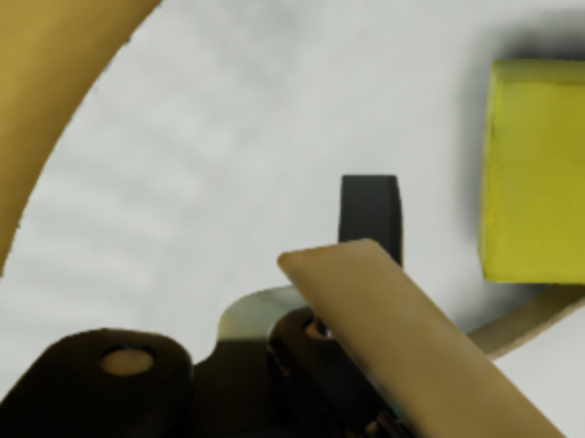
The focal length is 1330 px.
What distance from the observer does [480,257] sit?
208 mm

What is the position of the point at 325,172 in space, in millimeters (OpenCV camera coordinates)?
(5, -7, 210)

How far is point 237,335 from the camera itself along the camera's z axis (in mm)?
134

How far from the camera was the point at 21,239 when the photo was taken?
0.664 ft

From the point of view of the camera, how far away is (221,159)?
0.660 feet

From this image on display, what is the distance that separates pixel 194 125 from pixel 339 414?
9.4cm

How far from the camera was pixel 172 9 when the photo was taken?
0.617 feet

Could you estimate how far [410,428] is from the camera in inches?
3.78

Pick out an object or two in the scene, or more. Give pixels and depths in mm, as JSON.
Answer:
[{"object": "wide rubber band", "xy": [549, 306], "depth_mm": 208}, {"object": "yellow block", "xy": [549, 133], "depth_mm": 193}]

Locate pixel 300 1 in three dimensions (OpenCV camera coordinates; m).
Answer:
(0.001, -0.031, 0.189)

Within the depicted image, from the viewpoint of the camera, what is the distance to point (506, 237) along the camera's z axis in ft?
0.654

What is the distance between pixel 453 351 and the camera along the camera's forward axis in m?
0.105

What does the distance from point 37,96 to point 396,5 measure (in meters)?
0.058
